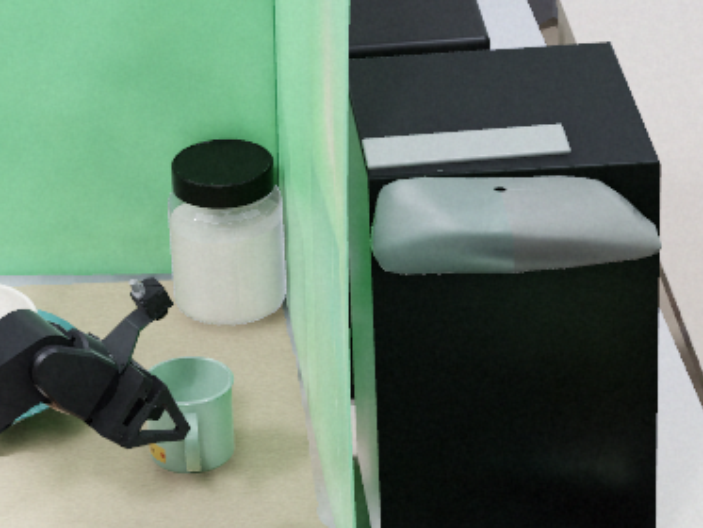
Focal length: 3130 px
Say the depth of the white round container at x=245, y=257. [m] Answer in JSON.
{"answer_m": 3.19}
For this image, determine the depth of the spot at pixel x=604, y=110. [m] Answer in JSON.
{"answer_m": 2.70}
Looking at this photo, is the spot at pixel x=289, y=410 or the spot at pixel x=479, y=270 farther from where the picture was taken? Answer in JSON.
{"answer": "spot at pixel x=289, y=410"}
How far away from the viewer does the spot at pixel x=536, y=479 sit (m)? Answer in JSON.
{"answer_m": 2.76}
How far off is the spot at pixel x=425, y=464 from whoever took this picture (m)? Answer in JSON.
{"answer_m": 2.75}
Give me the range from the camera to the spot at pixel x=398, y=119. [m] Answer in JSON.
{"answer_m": 2.70}
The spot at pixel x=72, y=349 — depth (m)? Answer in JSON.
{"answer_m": 2.69}
